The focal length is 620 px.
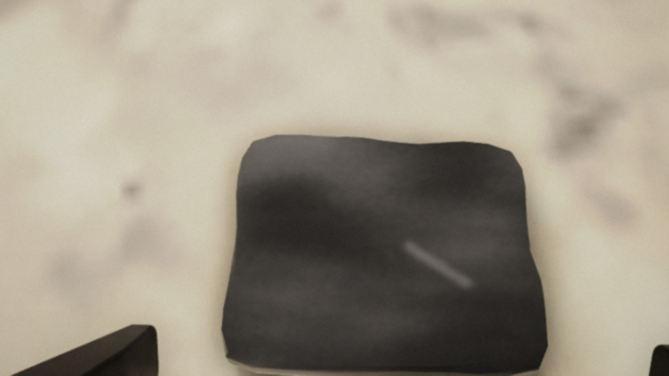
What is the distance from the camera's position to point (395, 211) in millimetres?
150

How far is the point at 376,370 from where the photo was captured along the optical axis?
13.5cm

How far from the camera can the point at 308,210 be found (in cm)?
15.1

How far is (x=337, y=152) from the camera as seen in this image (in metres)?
0.158

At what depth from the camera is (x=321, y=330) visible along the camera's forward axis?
0.449ft

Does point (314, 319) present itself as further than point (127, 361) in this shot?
Yes

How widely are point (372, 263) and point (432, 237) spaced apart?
0.052ft

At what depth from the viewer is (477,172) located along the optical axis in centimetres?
15.5

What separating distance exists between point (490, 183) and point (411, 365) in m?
0.049

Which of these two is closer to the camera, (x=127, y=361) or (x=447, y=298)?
(x=127, y=361)

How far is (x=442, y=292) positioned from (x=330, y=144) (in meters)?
0.047

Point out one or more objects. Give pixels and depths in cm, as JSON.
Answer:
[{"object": "black block", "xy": [322, 231], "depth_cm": 14.8}]

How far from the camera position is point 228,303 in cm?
14.2

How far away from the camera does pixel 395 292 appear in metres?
0.143

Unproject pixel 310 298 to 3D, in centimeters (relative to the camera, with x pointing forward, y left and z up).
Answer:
(14.1, 0.5, -2.5)

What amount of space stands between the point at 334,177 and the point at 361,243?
0.019 m

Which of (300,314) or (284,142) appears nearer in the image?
(300,314)

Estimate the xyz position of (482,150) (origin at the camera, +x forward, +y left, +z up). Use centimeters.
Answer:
(15.8, -3.8, 1.0)
